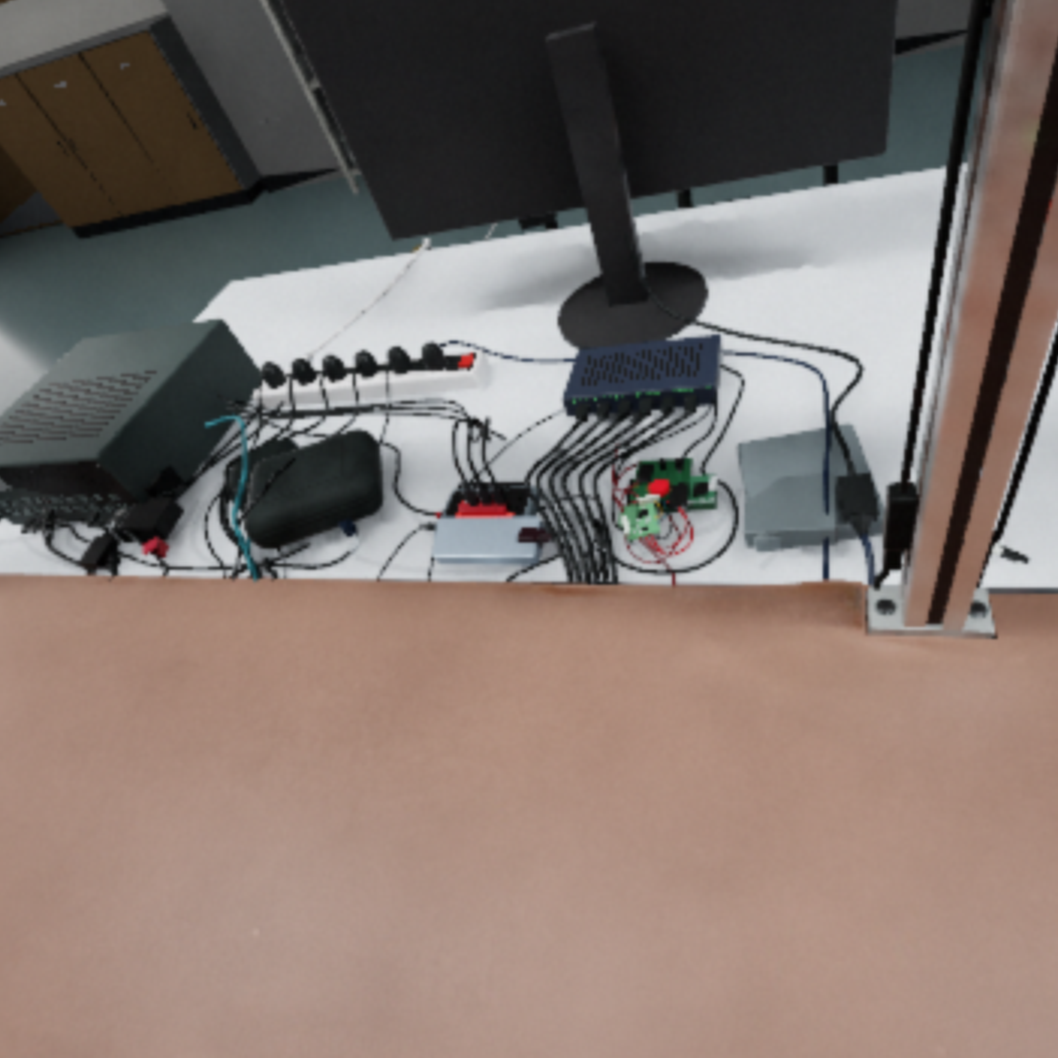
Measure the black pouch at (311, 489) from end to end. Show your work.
Real span ≈ 14.7 cm
Edges: (247, 512), (382, 465)
Span in pixels = √((382 − 247)² + (512 − 465)²) = 143 px
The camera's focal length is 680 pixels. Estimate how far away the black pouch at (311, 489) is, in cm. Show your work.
Distance from the camera = focal length × real span ÷ span in pixels = 680 × 14.7 ÷ 143 = 69.9 cm
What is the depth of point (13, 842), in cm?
57.7
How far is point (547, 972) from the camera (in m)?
0.415
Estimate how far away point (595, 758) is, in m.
0.496
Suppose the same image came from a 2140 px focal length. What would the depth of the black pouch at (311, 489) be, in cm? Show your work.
Distance from the camera = focal length × real span ÷ span in pixels = 2140 × 14.7 ÷ 143 = 220.0 cm
